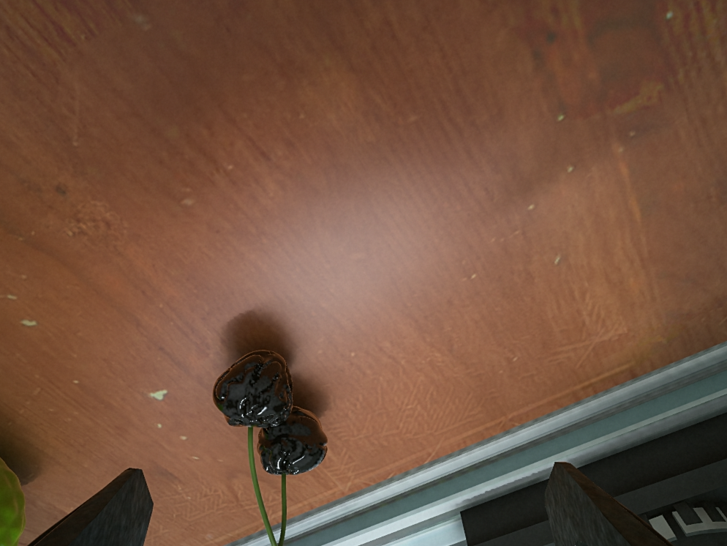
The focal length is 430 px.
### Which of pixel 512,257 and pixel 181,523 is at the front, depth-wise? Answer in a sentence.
From the camera's viewpoint, the closer of pixel 512,257 and pixel 181,523 is pixel 512,257.

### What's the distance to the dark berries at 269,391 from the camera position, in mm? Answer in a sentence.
Along the camera's viewing axis, the dark berries at 269,391 is 152 millimeters out.

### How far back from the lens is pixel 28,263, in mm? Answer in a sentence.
Seen from the camera, pixel 28,263 lies at a depth of 155 millimeters.

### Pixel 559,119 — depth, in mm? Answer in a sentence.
The distance from the camera to pixel 559,119 is 135 millimeters.

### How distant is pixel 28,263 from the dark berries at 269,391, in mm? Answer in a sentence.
The distance separating the dark berries at 269,391 and pixel 28,263 is roughly 98 millimeters.

